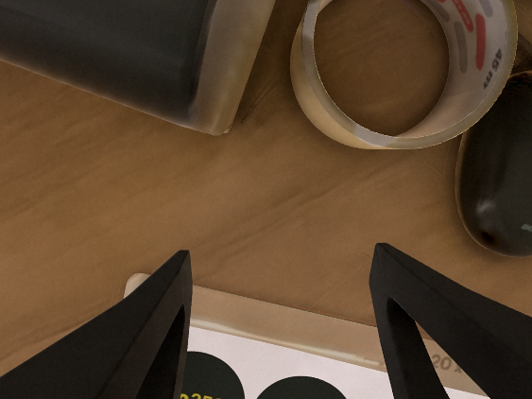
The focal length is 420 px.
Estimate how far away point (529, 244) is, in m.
0.208
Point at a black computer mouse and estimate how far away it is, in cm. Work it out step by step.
Pixel: (527, 138)
Edge pixels: (525, 71), (525, 256)
Apparent size = 256 - 71 = 185 px
Actual size: about 9.2 cm
Depth = focal length * actual size / apparent size = 420 * 9.2 / 185 = 20.9 cm
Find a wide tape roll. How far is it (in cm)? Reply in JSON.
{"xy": [478, 32], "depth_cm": 19.3}
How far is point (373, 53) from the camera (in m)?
0.223
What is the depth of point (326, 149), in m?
0.229
